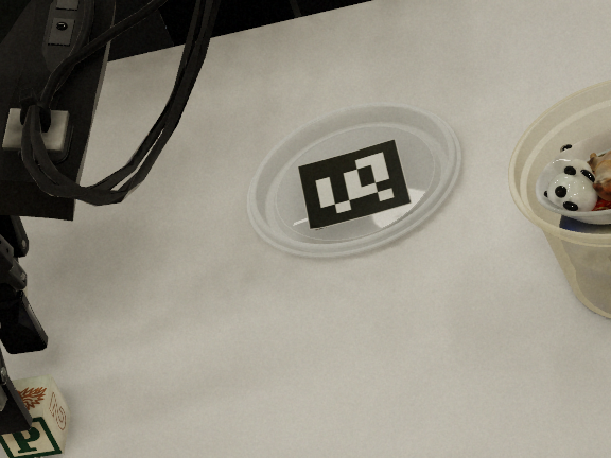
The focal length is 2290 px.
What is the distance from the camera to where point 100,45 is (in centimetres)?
103.1

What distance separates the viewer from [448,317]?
1.149 m

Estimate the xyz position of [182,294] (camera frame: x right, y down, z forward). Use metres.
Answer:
(-0.065, 0.035, 1.221)

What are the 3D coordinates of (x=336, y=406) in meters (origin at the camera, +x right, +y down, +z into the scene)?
(0.015, 0.088, 1.127)

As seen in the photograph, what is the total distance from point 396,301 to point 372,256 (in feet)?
0.130

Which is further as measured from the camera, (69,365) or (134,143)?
(134,143)

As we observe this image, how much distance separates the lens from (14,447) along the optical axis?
115.8 centimetres

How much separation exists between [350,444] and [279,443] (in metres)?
0.037

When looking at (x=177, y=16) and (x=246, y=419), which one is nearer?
(x=246, y=419)

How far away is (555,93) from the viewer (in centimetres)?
125.0

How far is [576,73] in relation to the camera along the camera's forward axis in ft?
4.126

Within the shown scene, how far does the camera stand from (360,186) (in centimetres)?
123.4

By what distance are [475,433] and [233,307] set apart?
174 millimetres

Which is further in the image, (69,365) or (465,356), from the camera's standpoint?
(69,365)

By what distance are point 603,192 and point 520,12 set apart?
246mm

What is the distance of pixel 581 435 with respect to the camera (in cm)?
106.6

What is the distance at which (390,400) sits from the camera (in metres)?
1.119
